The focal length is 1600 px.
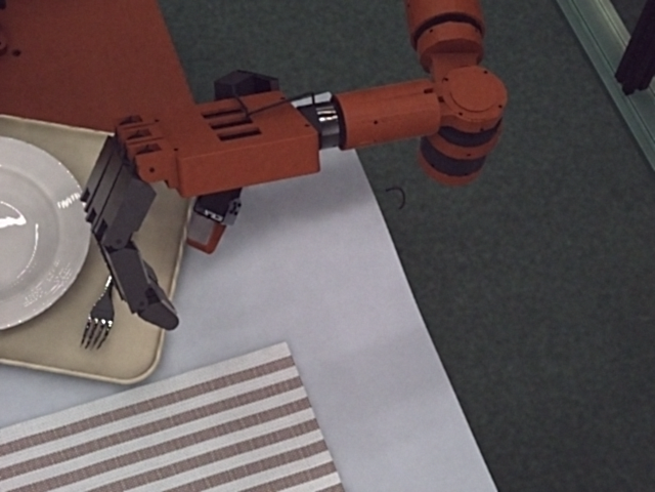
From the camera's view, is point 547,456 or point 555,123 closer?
point 547,456

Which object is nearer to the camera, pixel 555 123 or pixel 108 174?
pixel 108 174

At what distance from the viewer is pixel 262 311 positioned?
157.2 cm

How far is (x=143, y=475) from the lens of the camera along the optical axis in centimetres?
148.8

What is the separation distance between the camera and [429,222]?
2.364 m

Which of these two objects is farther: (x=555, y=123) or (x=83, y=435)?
(x=555, y=123)

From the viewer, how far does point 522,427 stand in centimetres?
223.2

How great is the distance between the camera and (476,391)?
2251 mm

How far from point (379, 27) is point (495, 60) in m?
0.190

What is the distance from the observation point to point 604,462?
2218mm

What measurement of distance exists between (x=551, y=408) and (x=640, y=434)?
128 mm

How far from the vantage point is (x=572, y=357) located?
2.285 m

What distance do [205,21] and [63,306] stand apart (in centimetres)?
102.4

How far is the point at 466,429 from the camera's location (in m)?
1.532

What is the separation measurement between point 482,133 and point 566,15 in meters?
1.121

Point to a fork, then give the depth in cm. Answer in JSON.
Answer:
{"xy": [104, 311], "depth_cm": 155.2}

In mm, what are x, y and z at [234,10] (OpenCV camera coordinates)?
(-145, -367, 2504)

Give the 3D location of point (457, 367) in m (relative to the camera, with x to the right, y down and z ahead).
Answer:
(0.184, 0.171, 2.265)
